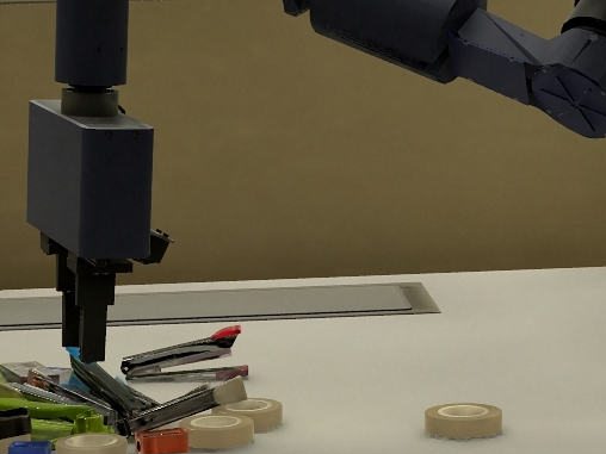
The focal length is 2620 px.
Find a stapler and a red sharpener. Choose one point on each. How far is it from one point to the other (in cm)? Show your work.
Stapler: at (144, 422), depth ≈ 176.5 cm
Red sharpener: at (162, 441), depth ≈ 172.2 cm
Offset across the image ≈ 2.0 cm
Depth offset = 176.5 − 172.2 = 4.3 cm
Total distance = √(offset across the image² + depth offset²) = √(2.0² + 4.3²) = 4.7 cm
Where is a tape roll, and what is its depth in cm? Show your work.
Location: (116, 448)
Opposite edges: (56, 450), (127, 450)
Apparent size = 127 − 56 = 71 px
Real size ≈ 4.6 cm
Depth = focal length × real size ÷ apparent size = 2620 × 4.6 ÷ 71 = 169.7 cm
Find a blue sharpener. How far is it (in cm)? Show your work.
Location: (31, 449)
Opposite edges: (8, 453), (51, 453)
Apparent size = 51 − 8 = 43 px
Real size ≈ 2.8 cm
Depth = focal length × real size ÷ apparent size = 2620 × 2.8 ÷ 43 = 170.6 cm
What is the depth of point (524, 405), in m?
1.85
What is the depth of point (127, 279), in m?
2.37
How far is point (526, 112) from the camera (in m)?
2.37
